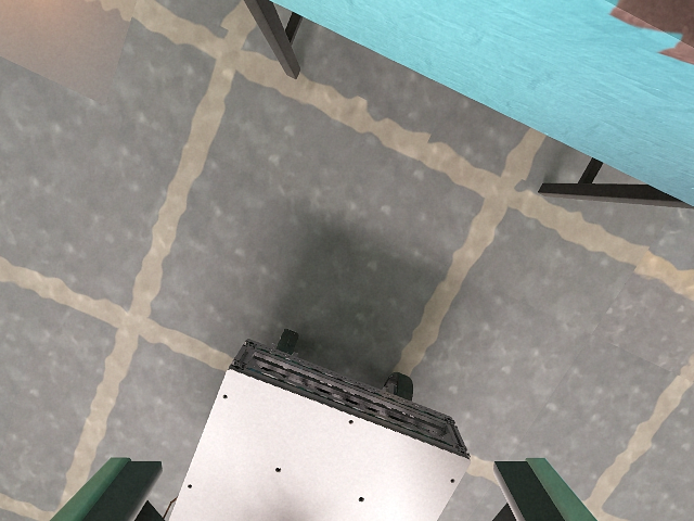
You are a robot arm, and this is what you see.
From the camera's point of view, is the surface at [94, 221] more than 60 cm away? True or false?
True
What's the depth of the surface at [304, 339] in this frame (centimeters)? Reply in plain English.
Its depth is about 106.8 cm.
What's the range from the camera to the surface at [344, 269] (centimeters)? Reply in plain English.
102.1 cm from the camera.
